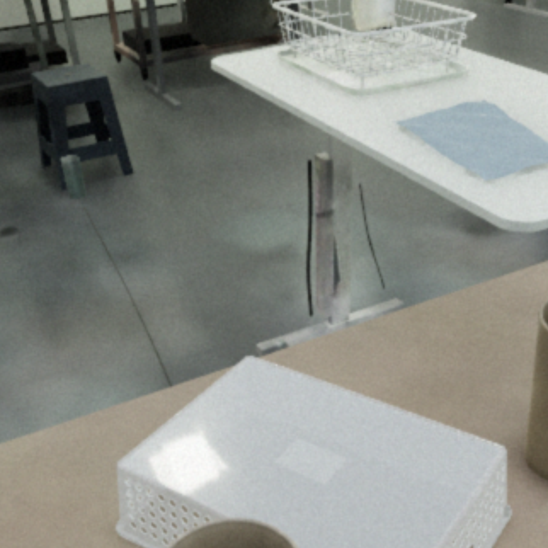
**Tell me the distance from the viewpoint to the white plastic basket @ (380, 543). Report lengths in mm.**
around 539 mm

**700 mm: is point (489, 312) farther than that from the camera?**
yes

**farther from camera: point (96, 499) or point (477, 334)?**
point (477, 334)

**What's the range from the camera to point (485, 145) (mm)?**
around 1486 mm

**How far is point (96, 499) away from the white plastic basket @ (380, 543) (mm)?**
around 290 mm

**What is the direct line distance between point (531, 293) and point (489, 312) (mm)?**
around 75 mm

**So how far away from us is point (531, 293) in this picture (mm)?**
around 989 mm

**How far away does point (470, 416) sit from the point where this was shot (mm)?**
around 778 mm

